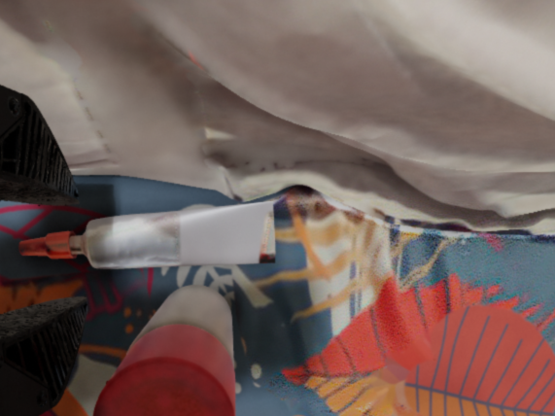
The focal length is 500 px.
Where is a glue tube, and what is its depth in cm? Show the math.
Location: (178, 247)
Opposite edges: (69, 240), (274, 232)
Size in pixels = sqrt((274 - 69)^2 + (240 - 232)^2) = 205 px
Actual size: about 10.1 cm
Depth = focal length * actual size / size in pixels = 500 * 10.1 / 205 = 24.6 cm
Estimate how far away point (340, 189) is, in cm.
25.0
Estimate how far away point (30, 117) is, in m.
0.15
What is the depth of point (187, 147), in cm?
22.8
